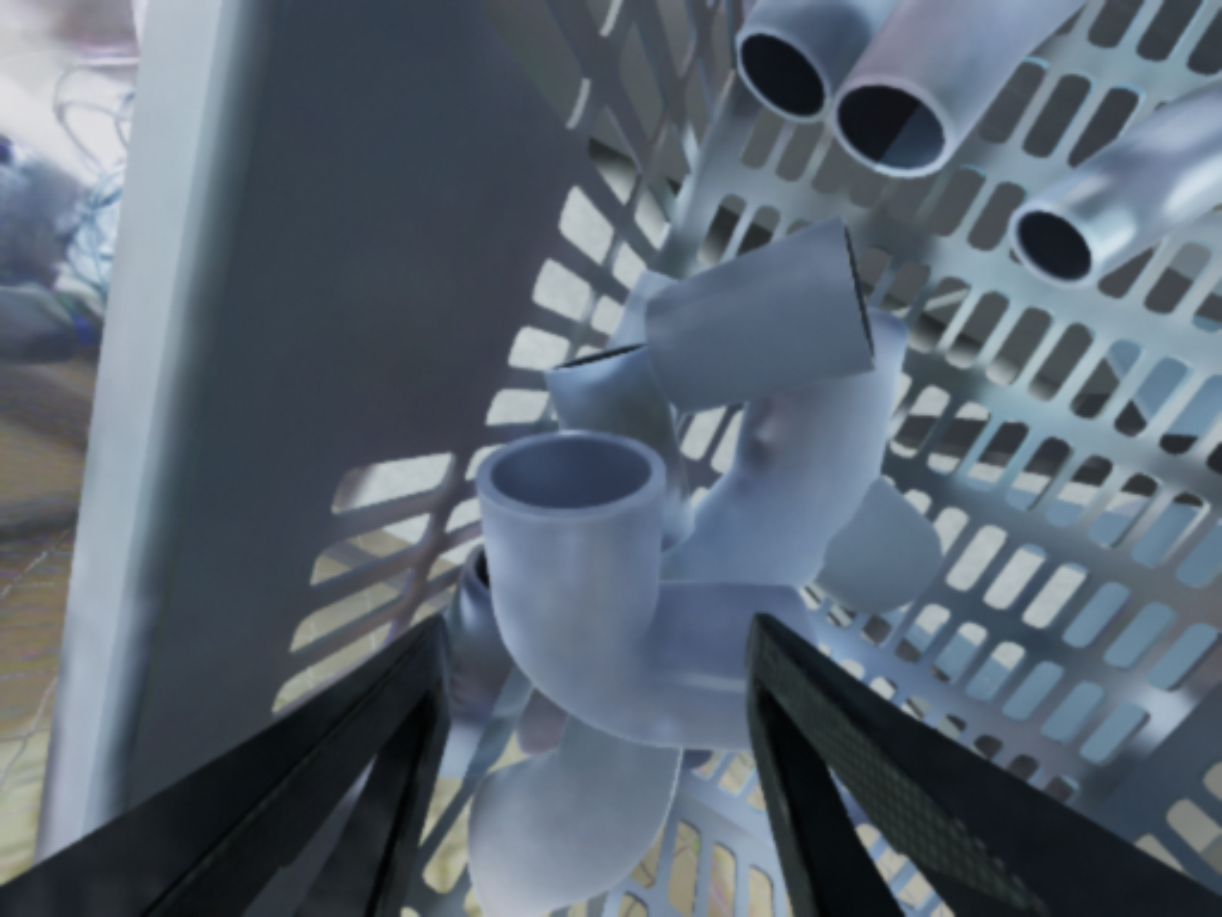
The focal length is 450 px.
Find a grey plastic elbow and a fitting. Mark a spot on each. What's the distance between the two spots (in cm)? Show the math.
Grey plastic elbow: at (607, 591), depth ≈ 10.4 cm
Fitting: at (743, 325), depth ≈ 11.8 cm
Gap across the image ≈ 7.4 cm
Depth gap = 11.8 - 10.4 = 1.4 cm
Total distance = √(gap across the image² + depth gap²) = √(7.4² + 1.4²) = 7.5 cm
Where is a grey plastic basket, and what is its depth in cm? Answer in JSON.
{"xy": [263, 192], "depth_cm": 5.8}
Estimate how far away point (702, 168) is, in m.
0.188
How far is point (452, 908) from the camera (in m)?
0.161
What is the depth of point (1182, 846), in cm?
16.0
